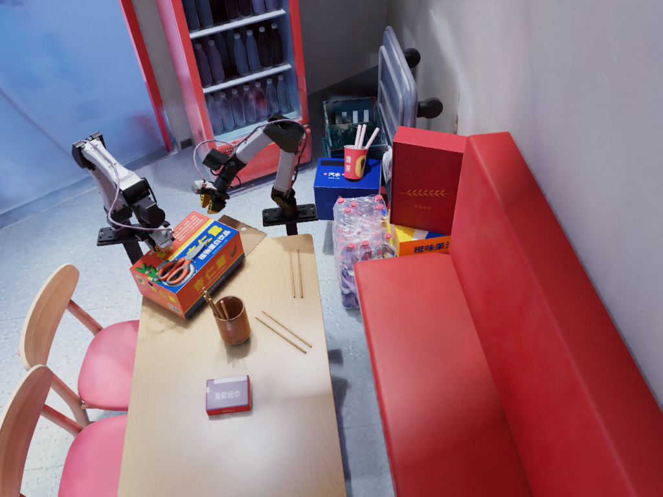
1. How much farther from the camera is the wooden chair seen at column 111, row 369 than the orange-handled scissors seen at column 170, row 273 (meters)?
Looks like 0.29 metres.
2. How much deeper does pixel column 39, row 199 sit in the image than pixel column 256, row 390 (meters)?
Roughly 1.74 metres farther from the camera.
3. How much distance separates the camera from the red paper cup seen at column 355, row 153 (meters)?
Its depth is about 2.72 metres.
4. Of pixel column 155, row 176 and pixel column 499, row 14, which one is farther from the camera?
That would be pixel column 155, row 176.
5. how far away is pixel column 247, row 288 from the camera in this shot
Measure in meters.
2.00 metres.
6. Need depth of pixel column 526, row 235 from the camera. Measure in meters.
It's roughly 1.69 metres from the lens.
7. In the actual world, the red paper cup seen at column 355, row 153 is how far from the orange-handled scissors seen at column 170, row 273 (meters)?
Roughly 1.19 metres in a straight line.
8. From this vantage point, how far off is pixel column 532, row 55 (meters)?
Approximately 1.78 metres.
